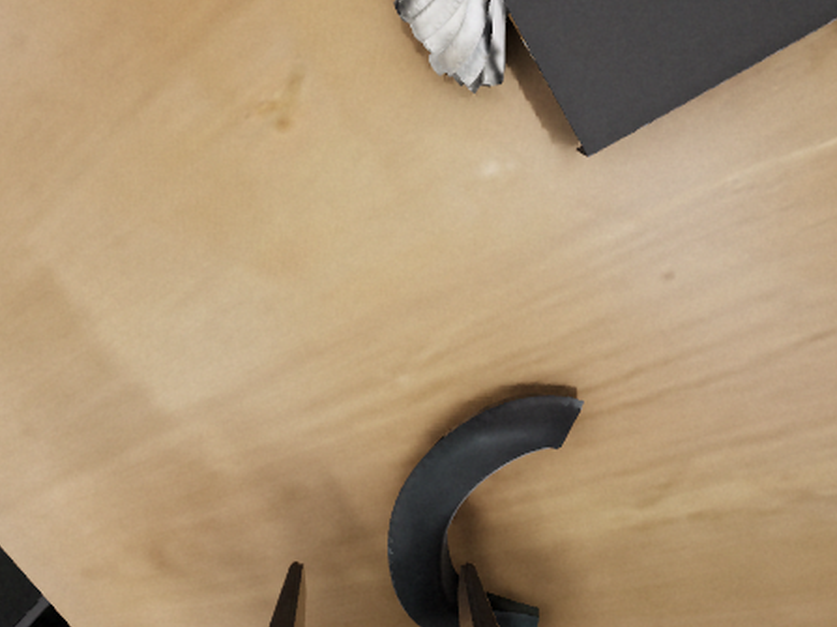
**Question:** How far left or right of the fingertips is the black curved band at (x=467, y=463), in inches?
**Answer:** Estimate: 0.8 inches right.

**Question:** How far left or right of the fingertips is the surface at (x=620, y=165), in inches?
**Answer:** Estimate: 1.8 inches right.

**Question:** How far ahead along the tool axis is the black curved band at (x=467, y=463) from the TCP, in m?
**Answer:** 0.012 meters.

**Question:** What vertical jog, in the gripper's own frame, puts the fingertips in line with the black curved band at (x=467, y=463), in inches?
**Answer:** Go 0.9 inches up.

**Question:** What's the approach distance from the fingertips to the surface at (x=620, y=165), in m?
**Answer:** Close to 0.018 meters.

